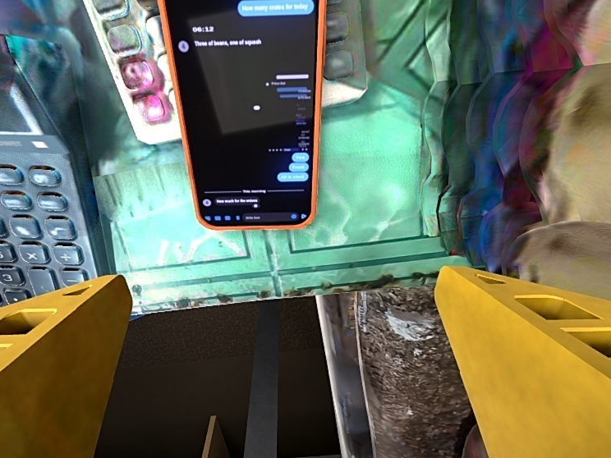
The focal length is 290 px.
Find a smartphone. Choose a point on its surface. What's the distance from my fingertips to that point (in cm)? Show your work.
Where the fingertips would meet: pixel (282, 281), depth ≈ 9.2 cm
Smartphone: pixel (236, 13), depth ≈ 13.6 cm
Ahead = object depth - fingertip depth = 13.6 - 9.2 = 4.4 cm
Right of the fingertips ≈ -2.0 cm
Down from the fingertips ≈ -10.9 cm
Distance = √(ahead² + right² + down²) = √(4.4² + (-2.0)² + (-10.9)²) = 11.9 cm
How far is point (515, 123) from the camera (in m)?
0.119
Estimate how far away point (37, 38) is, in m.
0.168
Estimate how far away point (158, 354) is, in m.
1.281
